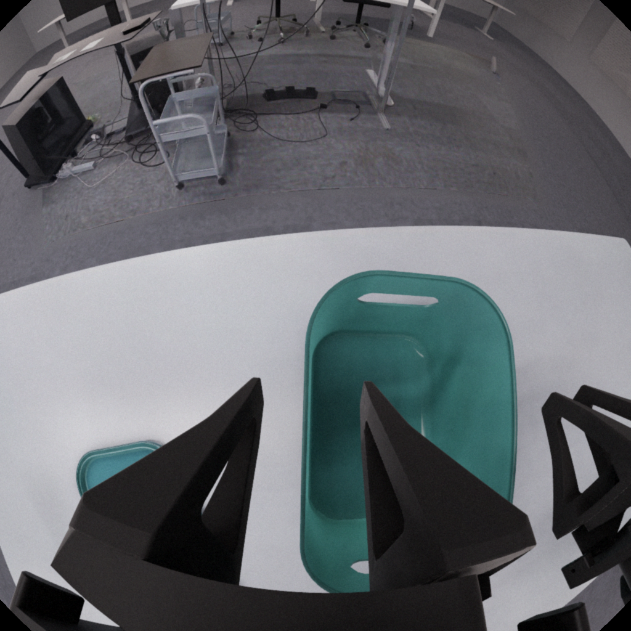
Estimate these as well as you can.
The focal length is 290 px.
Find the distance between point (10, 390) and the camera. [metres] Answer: 0.275 metres
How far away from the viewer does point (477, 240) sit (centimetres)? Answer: 40.6 centimetres
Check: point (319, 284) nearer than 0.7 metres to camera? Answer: yes
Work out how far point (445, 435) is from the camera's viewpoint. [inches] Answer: 11.0 inches
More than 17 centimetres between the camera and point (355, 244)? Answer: yes
